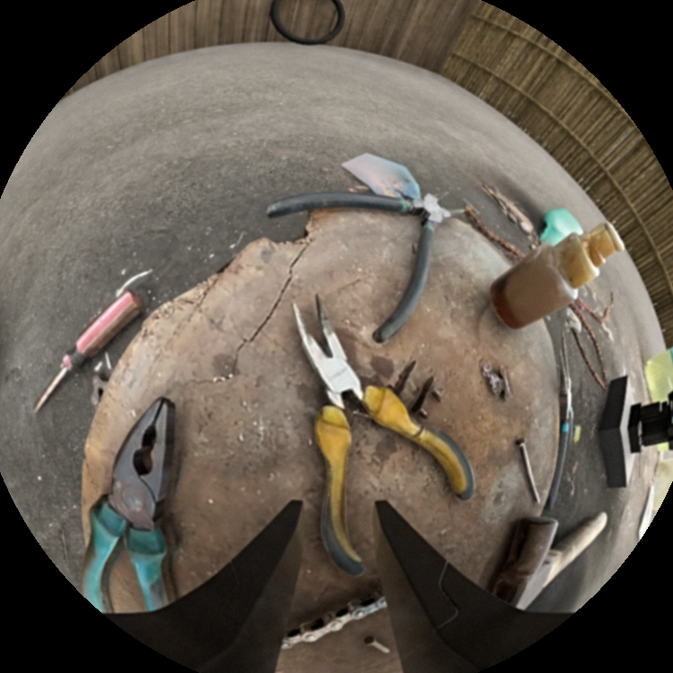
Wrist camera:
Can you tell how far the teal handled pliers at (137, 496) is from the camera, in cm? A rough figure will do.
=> Approx. 6 cm.
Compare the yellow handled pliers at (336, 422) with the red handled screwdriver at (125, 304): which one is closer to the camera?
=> The yellow handled pliers.
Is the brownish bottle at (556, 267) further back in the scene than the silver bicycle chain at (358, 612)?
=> Yes.
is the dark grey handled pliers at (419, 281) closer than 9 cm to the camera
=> No.
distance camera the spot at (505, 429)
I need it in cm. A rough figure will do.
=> Approx. 12 cm.
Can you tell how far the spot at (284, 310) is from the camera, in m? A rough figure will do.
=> Approx. 0.12 m.
